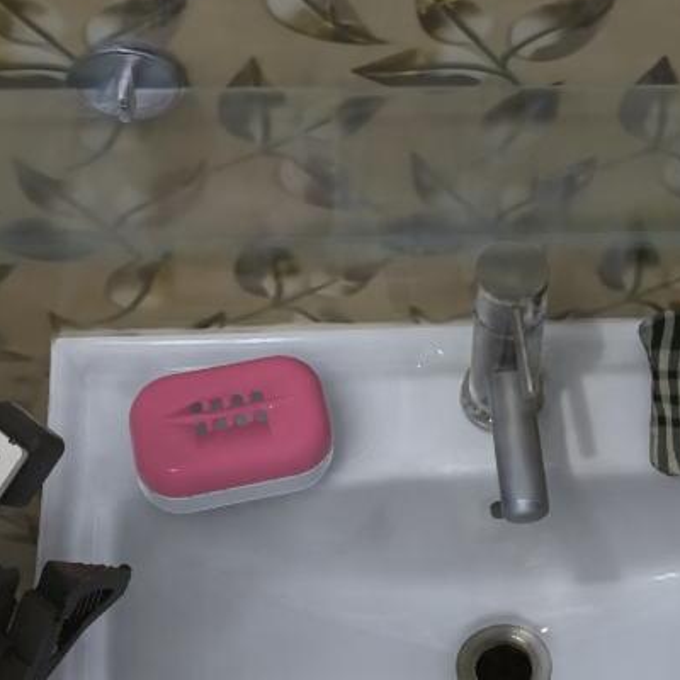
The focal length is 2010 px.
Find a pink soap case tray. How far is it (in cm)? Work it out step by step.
Position in the image: (235, 459)
Edges: (130, 445), (328, 406)
Size in pixels = sqrt((328 - 130)**2 + (445 - 406)**2) = 202 px
Physical size ~ 11.7 cm
Depth = focal length * physical size / size in pixels = 2010 * 11.7 / 202 = 116.4 cm
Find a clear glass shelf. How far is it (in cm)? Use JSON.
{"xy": [189, 181], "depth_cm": 105.1}
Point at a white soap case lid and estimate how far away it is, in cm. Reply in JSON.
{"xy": [276, 485], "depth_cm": 119.5}
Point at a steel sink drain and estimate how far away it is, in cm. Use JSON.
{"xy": [473, 648], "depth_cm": 129.6}
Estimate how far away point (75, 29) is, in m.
1.047
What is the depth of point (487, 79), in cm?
110.4
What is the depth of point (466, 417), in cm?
125.0
